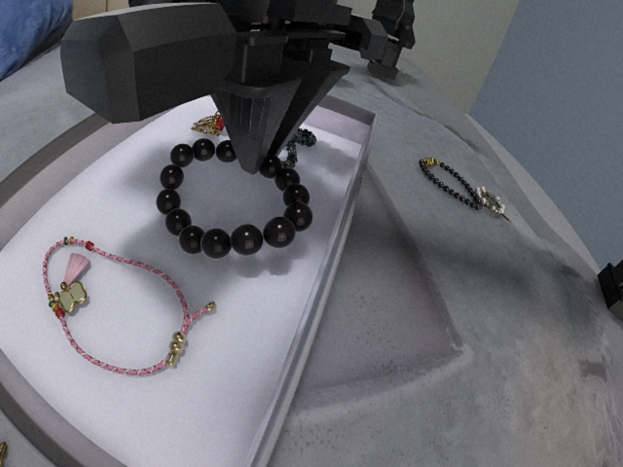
Which one's nearer, the pink cord bracelet at x=78, y=262 or the gold chain at x=214, y=127?
pink cord bracelet
Can you estimate how far the large black bead bracelet at x=279, y=229 is from the spot at x=175, y=188 (m)? Number only.
0.07
Find the distance between the large black bead bracelet at x=279, y=229 and the camera. In m, please. Number only.
0.13
Does the camera see the spot at x=399, y=26 at a greater distance than the small black bead bracelet at x=456, y=196? Yes or no?
Yes
For the spot at x=467, y=220 and the spot at x=406, y=302, which is farther from the camera?
spot at x=467, y=220
